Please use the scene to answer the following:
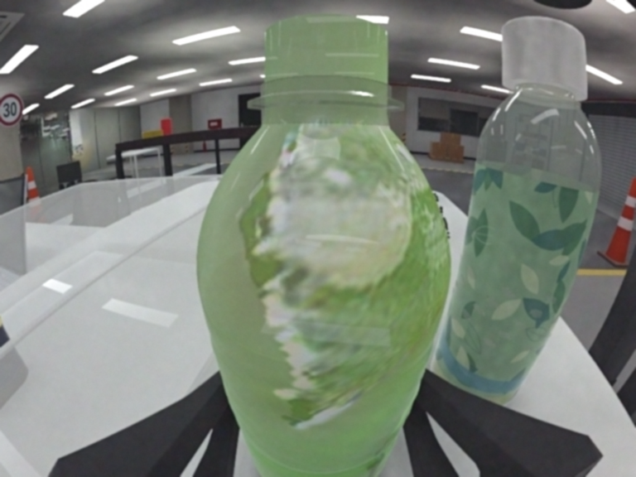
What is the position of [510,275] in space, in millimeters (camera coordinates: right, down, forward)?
(71, 14, 89)

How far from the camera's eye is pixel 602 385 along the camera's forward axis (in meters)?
0.106

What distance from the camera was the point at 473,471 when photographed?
0.286 ft

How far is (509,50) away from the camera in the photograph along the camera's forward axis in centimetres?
7.6

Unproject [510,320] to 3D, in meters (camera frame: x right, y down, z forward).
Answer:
(0.076, 0.033, 0.092)

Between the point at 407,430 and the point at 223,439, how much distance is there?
63 millimetres

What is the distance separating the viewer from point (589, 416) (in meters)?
0.090

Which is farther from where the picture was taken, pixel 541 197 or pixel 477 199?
pixel 477 199

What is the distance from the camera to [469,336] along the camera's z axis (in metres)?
0.109

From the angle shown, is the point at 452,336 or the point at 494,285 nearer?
the point at 494,285

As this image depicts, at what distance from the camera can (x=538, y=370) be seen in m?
0.136

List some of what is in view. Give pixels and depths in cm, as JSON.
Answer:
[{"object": "green bottle", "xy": [279, 228], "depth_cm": 4.1}, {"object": "white capped bottle", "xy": [518, 214], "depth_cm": 8.2}]

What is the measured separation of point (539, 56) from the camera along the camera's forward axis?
0.065 m

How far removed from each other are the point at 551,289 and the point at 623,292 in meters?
0.361

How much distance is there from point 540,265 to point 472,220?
3.5 centimetres

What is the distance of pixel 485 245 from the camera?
0.320 ft

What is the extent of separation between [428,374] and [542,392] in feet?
0.400
